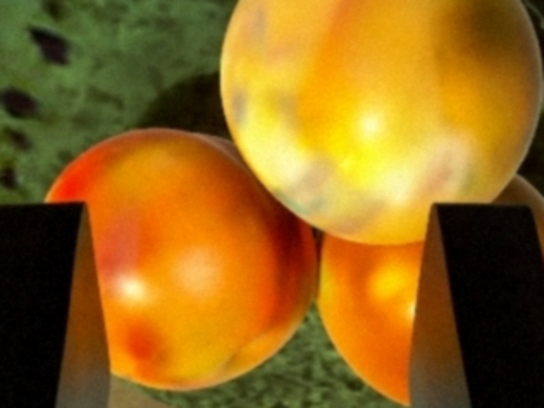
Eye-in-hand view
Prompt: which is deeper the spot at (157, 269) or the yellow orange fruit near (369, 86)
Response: spot at (157, 269)

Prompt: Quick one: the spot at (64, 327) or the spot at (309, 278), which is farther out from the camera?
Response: spot at (309, 278)

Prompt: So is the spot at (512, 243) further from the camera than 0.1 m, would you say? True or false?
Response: false

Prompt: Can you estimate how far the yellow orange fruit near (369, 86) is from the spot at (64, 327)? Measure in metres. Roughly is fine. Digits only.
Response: 0.13

